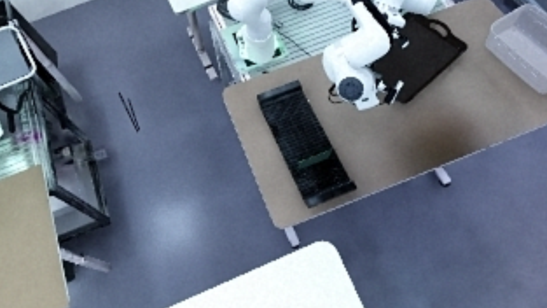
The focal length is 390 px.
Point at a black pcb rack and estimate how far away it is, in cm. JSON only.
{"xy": [299, 135], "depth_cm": 144.0}
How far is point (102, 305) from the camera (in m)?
2.189
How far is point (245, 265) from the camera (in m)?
2.203
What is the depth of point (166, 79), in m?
2.776
